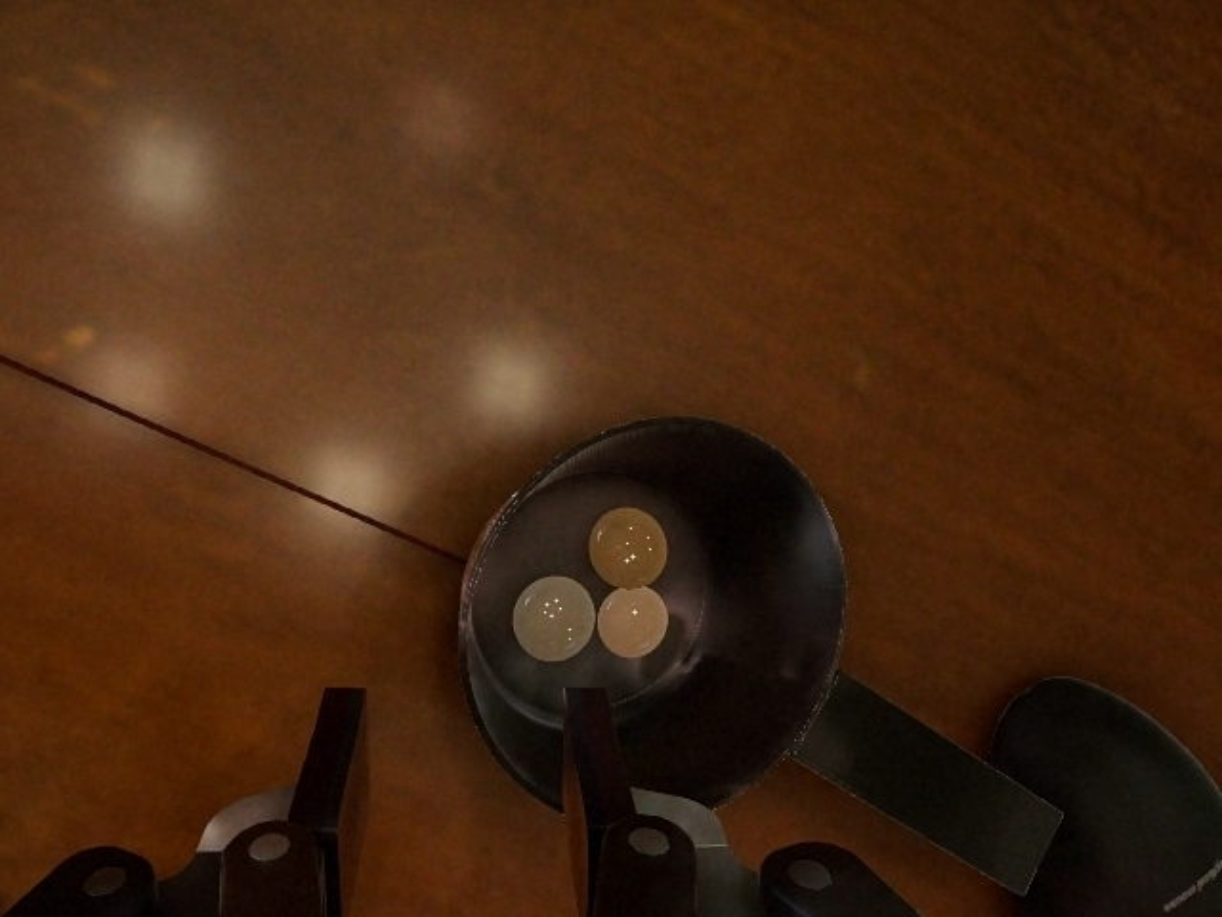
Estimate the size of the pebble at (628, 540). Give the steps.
True size ≈ 2.0 cm
Edges: (628, 508), (628, 590)
Apparent size = 590 - 508 = 82 px
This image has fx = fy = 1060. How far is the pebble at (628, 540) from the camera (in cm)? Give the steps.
Distance = focal length · true size / apparent size = 1060 · 2.0 / 82 = 25.9 cm
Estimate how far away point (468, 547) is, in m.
0.26
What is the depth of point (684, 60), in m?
0.27
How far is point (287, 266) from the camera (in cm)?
24.4
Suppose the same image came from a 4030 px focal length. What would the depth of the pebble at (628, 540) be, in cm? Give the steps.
Distance = focal length · true size / apparent size = 4030 · 2.0 / 82 = 98.3 cm
